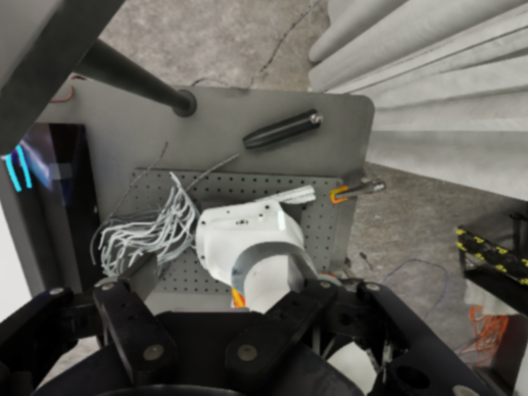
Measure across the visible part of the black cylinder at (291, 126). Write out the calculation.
Real size ≈ 15.0 cm
Edge pixels: (244, 143), (322, 116)
Apparent size = √((322 − 244)² + (143 − 116)²) = 83 px
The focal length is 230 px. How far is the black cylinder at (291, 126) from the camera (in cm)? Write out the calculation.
Depth = focal length × real size / apparent size = 230 × 15.0 / 83 = 41.6 cm
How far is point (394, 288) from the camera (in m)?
1.57
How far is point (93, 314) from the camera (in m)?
0.10
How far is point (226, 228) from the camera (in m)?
0.41
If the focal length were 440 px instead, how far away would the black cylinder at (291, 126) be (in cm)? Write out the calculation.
Depth = focal length × real size / apparent size = 440 × 15.0 / 83 = 79.5 cm
